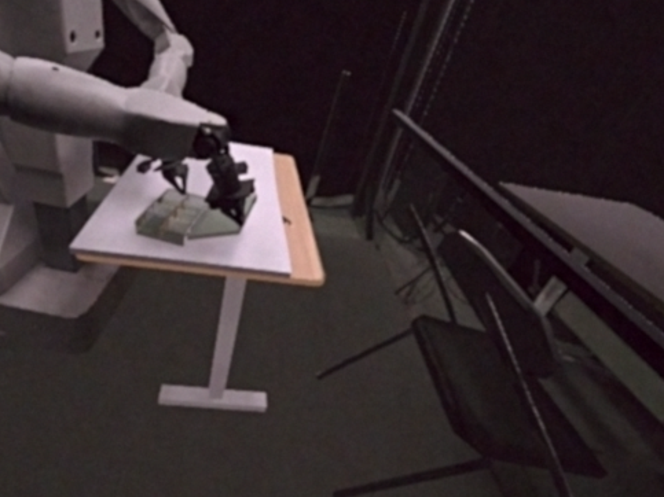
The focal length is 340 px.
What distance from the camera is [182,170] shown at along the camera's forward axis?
0.827 meters

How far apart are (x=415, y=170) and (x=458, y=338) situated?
128.5cm

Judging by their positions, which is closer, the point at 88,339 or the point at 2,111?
the point at 2,111

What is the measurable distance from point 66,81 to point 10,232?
84.8 cm

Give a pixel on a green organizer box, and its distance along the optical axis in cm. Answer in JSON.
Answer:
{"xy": [162, 220], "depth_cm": 77.4}

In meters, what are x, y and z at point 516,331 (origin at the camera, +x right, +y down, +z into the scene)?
(0.348, 0.153, 0.810)

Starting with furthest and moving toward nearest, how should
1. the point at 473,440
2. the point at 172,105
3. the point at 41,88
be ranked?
the point at 473,440 > the point at 172,105 > the point at 41,88

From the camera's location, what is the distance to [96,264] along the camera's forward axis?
45.13 inches

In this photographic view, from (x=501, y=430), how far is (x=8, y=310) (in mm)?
1414

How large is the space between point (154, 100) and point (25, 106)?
18.7 cm

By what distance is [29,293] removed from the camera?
37.94 inches

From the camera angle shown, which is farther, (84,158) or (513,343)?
(84,158)

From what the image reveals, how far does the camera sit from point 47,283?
1.012 metres

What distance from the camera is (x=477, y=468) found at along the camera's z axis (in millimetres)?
928

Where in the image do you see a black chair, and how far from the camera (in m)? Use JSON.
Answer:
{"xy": [481, 370], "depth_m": 1.112}

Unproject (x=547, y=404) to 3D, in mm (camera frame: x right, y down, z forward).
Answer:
(526, 384, 1086)

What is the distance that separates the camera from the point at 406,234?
2.277 meters

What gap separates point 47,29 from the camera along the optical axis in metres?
0.625

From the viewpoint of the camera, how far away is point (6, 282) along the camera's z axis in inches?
36.22
